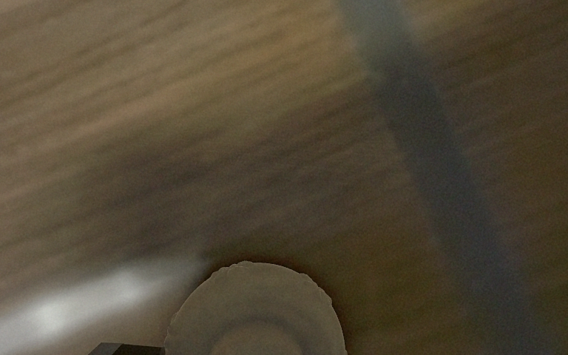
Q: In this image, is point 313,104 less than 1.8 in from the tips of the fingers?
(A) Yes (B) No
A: (B)
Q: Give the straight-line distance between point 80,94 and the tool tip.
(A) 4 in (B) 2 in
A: (A)
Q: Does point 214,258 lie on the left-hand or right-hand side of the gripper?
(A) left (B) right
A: (A)
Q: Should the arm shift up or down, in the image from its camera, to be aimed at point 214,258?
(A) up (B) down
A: (A)
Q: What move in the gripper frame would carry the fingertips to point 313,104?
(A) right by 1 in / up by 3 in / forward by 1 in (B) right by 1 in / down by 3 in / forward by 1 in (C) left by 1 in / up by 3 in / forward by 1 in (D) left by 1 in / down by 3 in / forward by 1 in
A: (A)
